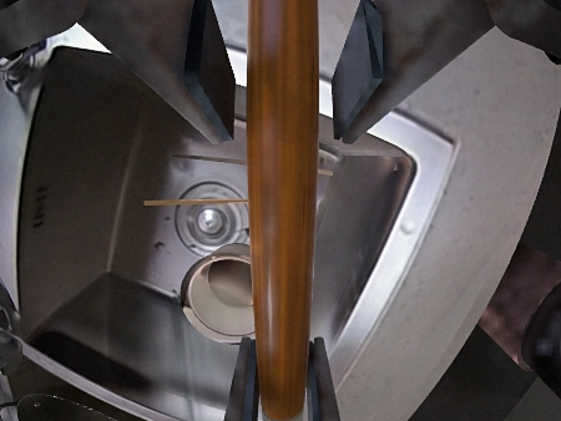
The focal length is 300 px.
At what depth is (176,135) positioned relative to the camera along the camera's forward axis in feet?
1.301

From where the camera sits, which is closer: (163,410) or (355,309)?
(355,309)

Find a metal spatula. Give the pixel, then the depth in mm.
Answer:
[291,217], 85 mm

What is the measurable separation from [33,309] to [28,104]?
0.227 m

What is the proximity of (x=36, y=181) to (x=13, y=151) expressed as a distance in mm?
41

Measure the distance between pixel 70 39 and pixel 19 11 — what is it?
0.255 metres

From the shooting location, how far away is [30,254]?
24.2cm

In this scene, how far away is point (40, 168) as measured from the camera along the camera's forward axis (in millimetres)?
228

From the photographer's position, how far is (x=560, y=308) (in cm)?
26.1

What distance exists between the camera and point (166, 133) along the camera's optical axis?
0.396m

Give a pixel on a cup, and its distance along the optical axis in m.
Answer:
(241, 249), 0.380 m

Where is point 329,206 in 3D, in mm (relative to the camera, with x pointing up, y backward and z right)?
(6, -394, 64)

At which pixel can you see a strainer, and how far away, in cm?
[221, 221], 41.7 cm

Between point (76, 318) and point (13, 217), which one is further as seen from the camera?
point (76, 318)

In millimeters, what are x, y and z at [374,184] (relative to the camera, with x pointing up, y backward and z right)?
(23, -261, 83)

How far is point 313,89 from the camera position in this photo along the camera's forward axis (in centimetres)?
7.9

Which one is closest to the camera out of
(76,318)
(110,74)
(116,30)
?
(116,30)

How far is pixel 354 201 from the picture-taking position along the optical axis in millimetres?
301

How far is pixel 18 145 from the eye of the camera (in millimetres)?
195

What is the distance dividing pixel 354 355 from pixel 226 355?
8.20 inches
